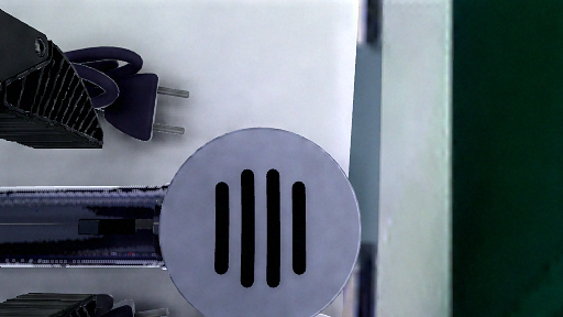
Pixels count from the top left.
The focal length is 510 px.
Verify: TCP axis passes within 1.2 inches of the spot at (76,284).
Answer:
no
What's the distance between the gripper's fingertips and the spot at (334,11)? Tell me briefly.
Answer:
Something like 7.5 inches.
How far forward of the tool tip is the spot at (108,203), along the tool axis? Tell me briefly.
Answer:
Something like 0.6 inches.
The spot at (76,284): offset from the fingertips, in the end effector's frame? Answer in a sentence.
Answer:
The TCP reaches the spot at (76,284) after a tool-frame translation of 1.2 inches left, 1.3 inches down and 2.7 inches forward.
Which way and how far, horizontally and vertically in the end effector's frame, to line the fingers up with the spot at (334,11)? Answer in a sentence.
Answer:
Aligning the claw with the spot at (334,11) in the gripper's own frame takes 4.0 inches right and 4.7 inches up.
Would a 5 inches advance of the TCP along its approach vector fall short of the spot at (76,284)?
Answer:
no
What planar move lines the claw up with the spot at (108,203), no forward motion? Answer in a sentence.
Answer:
0.3 inches right and 0.2 inches up should do it.
